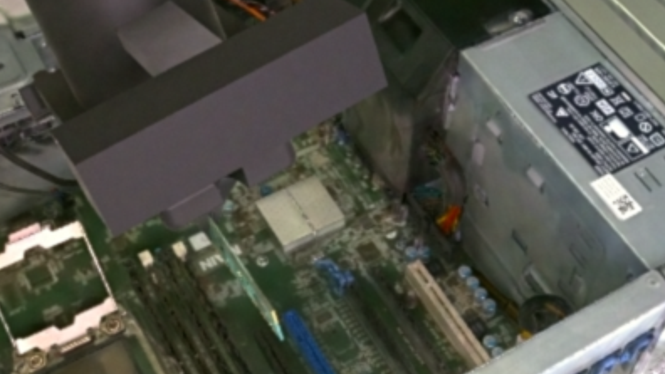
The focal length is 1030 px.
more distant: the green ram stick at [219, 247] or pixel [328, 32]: The green ram stick at [219, 247].
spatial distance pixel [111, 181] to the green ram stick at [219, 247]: 17.9 centimeters.
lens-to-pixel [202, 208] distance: 35.1 centimeters.
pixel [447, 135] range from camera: 61.3 centimeters.
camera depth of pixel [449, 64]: 56.5 centimeters.
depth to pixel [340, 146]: 70.3 centimeters.
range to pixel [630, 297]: 45.8 centimeters.
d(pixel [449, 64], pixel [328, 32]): 28.5 centimeters.
